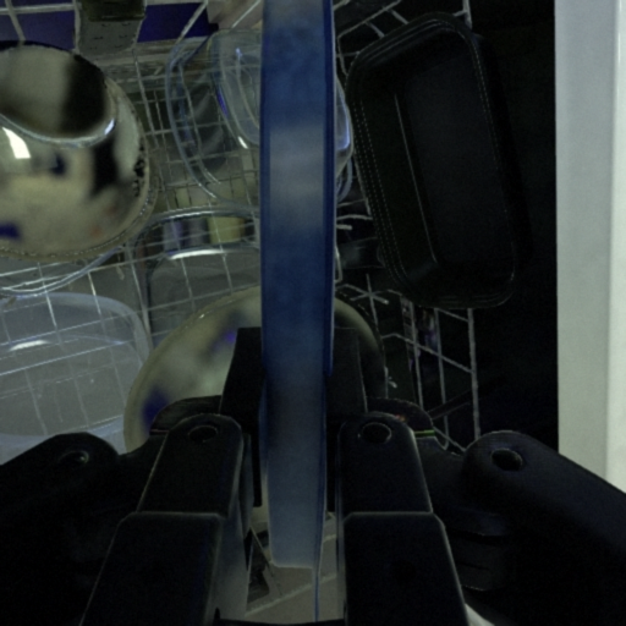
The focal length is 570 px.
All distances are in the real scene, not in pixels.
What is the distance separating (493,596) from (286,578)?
2.256ft

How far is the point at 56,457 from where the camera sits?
0.08m

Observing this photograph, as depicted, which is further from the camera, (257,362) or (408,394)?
(408,394)

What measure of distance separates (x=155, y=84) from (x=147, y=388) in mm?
501

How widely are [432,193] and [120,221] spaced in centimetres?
28.4

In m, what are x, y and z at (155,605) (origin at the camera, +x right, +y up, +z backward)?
(-0.015, -0.029, -0.056)

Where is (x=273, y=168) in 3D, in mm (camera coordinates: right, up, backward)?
(-7, 25, -100)

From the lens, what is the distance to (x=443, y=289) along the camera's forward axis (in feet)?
1.75

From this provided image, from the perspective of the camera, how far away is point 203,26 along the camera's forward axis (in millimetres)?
1038

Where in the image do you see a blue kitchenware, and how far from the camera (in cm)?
(302, 111), 10.1 cm

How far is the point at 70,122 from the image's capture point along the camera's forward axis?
1.353 feet

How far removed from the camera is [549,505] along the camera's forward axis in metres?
0.07

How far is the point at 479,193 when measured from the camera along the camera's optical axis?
1.652 ft

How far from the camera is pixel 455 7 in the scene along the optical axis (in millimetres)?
790

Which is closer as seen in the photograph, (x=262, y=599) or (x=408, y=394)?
(x=262, y=599)

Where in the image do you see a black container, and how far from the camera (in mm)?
(448,108), 499 mm

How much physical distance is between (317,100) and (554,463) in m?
0.07

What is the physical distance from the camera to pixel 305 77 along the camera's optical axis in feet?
0.34

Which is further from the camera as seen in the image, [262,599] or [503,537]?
[262,599]
